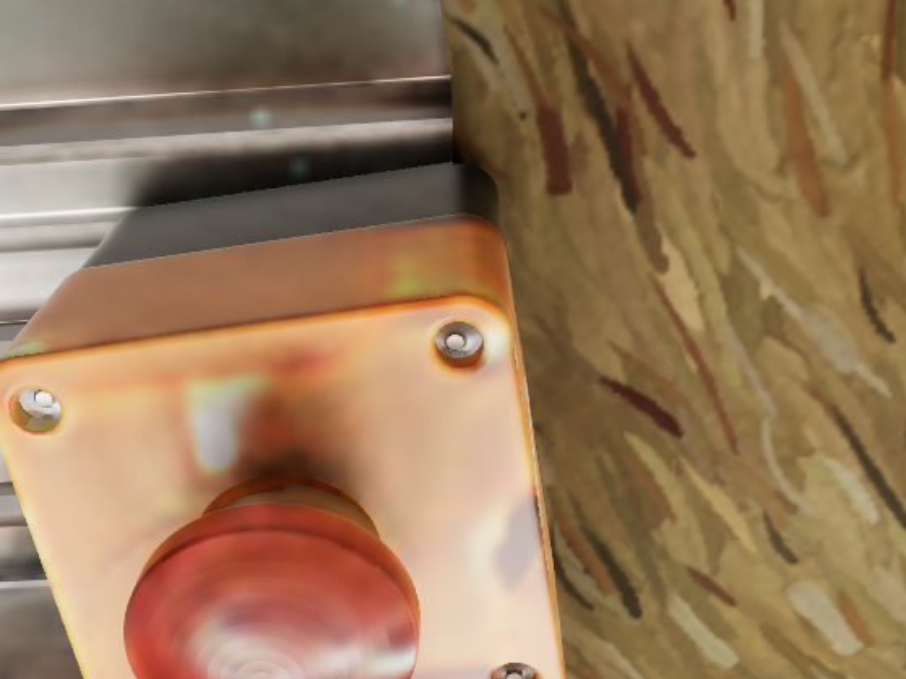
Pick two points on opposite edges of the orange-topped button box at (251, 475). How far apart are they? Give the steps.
True size ≈ 7.6 cm
Edge pixels: (22, 510), (534, 434)
Size in the image = √((534 − 22)² + (510 − 434)²) = 518 px
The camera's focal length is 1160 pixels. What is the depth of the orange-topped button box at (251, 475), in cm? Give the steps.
Depth = focal length × true size ÷ size in the image = 1160 × 7.6 ÷ 518 = 17.0 cm
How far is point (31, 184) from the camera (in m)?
0.22
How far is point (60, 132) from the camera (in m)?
0.23
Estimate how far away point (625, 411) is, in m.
0.23
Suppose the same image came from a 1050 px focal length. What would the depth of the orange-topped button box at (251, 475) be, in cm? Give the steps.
Depth = focal length × true size ÷ size in the image = 1050 × 7.6 ÷ 518 = 15.4 cm
